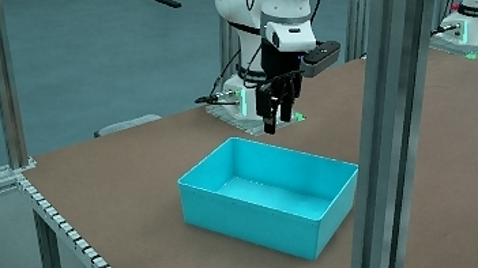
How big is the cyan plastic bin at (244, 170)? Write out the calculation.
Physical span ≈ 36.0 cm
Opposite edges: (181, 178), (345, 215)
Span in the image = √((345 − 181)² + (215 − 178)²) = 168 px
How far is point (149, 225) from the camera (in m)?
1.401
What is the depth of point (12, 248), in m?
2.583
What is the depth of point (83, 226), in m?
1.398
